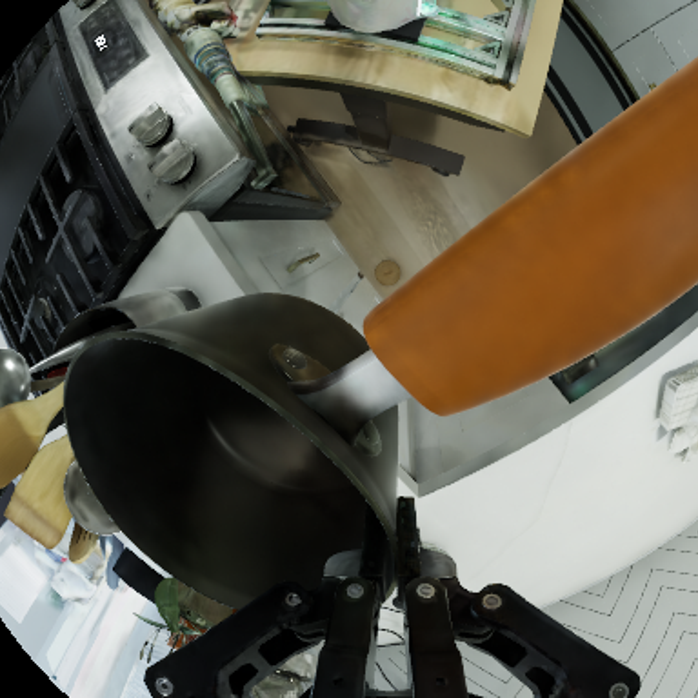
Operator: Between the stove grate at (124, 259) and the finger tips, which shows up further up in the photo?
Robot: The stove grate at (124, 259)
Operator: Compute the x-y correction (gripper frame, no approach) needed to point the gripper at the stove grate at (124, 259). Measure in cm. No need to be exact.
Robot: Left 34 cm and up 11 cm
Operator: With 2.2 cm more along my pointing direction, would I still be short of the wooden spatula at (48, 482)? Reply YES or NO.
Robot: NO
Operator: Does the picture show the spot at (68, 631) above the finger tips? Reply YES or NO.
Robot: NO
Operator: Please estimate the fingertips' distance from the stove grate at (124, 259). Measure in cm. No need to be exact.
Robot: ~43 cm
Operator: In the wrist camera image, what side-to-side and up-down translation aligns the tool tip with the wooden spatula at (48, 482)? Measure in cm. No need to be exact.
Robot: Left 29 cm and down 5 cm
